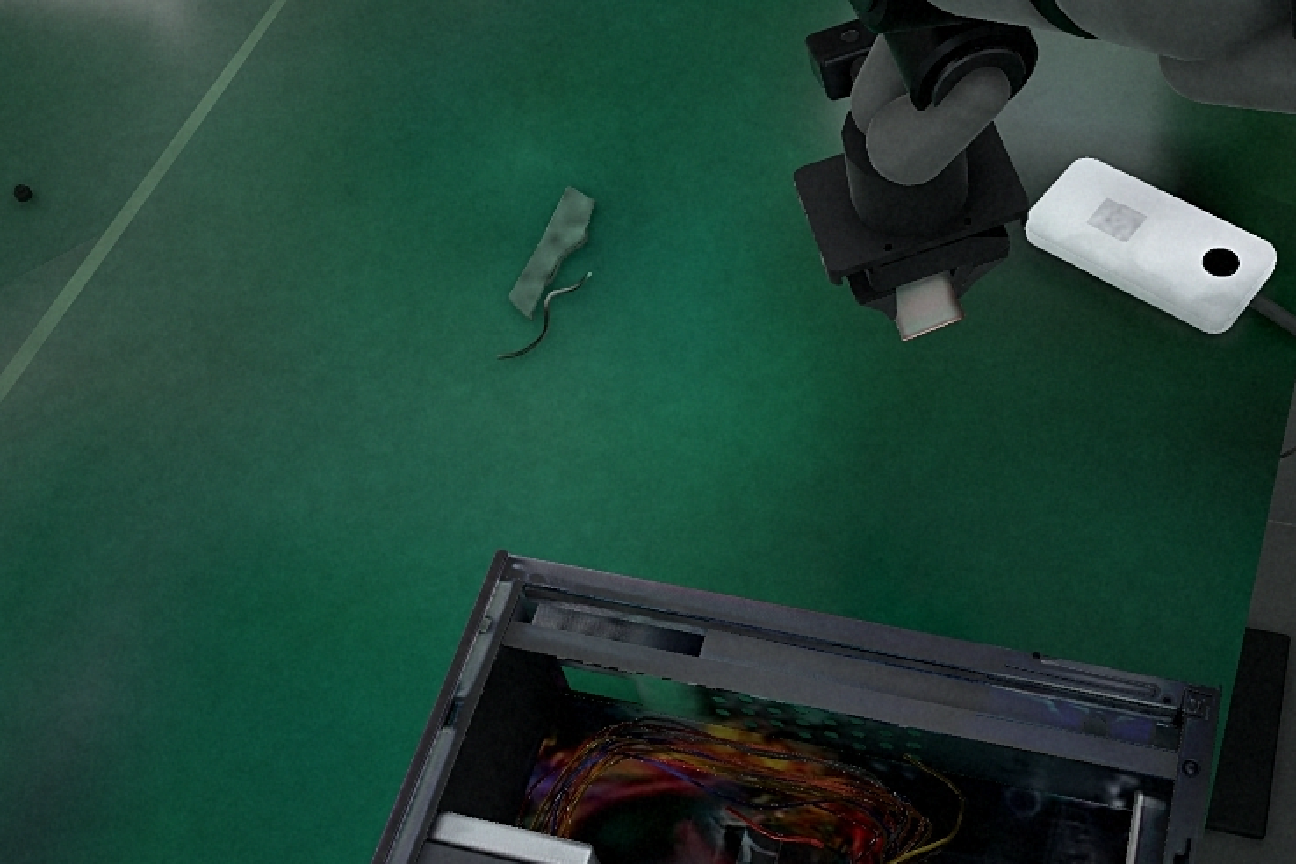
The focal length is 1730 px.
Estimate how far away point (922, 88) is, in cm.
73.9
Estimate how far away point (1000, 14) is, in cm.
60.6
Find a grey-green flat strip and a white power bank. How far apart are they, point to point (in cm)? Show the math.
Grey-green flat strip: pixel (568, 225), depth ~ 117.0 cm
White power bank: pixel (1147, 227), depth ~ 110.4 cm
Offset in the image plane ~ 37.7 cm
Depth offset = 117.0 - 110.4 = 6.6 cm
Distance = sqrt(offset in the image plane**2 + depth offset**2) = sqrt(37.7**2 + 6.6**2) = 38.3 cm
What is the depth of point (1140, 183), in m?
1.124
